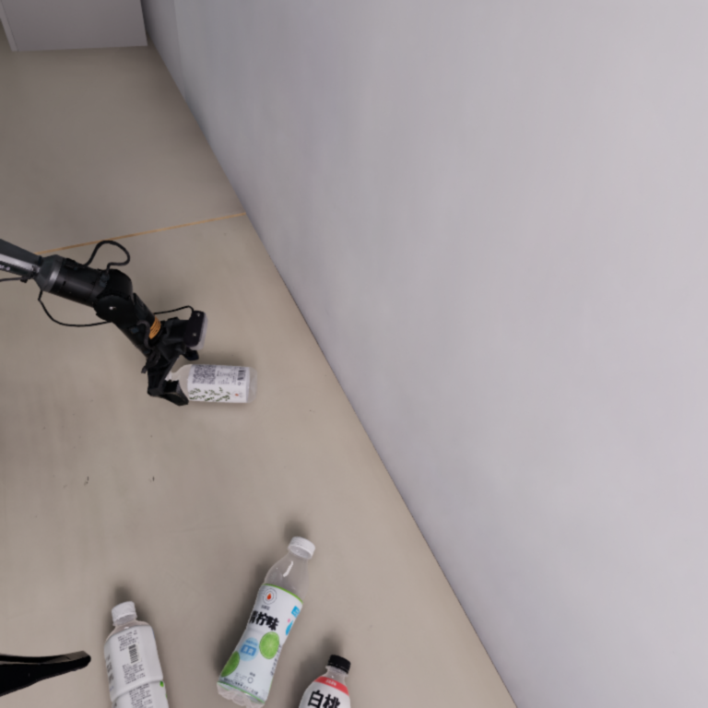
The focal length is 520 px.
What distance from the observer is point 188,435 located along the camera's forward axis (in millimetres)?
960

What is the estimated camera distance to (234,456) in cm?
94.5

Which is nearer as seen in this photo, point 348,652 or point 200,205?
point 348,652

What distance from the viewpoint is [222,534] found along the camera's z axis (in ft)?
2.807

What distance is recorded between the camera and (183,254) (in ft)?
4.148

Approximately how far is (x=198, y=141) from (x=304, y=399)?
3.241 ft

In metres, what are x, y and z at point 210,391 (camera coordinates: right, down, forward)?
(-0.267, 0.069, 0.971)

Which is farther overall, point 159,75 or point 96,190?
point 159,75

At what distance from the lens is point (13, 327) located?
41.85 inches

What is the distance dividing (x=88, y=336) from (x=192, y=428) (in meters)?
0.317

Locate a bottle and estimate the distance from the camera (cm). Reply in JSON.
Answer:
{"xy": [125, 665], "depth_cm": 67.5}

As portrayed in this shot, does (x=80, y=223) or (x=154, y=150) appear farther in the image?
(x=154, y=150)

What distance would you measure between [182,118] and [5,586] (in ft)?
4.622

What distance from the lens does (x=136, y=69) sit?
182.5 cm

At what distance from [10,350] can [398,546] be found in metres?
0.834

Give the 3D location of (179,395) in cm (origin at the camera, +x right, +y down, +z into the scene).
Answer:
(-30.8, 7.4, 91.9)

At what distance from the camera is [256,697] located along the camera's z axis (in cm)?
67.1

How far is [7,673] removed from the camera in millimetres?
352
